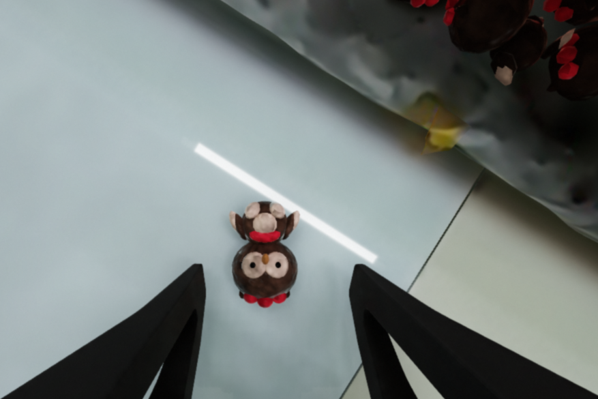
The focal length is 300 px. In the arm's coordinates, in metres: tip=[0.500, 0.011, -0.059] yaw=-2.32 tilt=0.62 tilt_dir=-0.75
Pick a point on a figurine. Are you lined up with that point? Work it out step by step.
Figurine: at (504, 9)
Where the gripper would land if lowered straight down: (275, 272)
Gap right in the picture ≈ 0.068 m
Gap up in the picture ≈ 0.082 m
Picture right, in the arm's axes = (cos(yaw), sin(yaw)) = (cos(-2.32), sin(-2.32)) = (-0.681, -0.732)
Picture up, in the arm's axes = (-sin(yaw), cos(yaw)) = (0.732, -0.681)
Move = gap right * picture right + gap up * picture up = 0.068 * (-0.681, -0.732) + 0.082 * (0.732, -0.681) = (0.014, -0.106) m
Target = tip + move = (0.500, 0.011) + (0.014, -0.106) = (0.514, -0.095) m
Length of the move = sqrt(0.014^2 + (-0.106)^2) = 0.107 m
Lined up (within 0.02 m)? 0.107 >= 0.02, so no
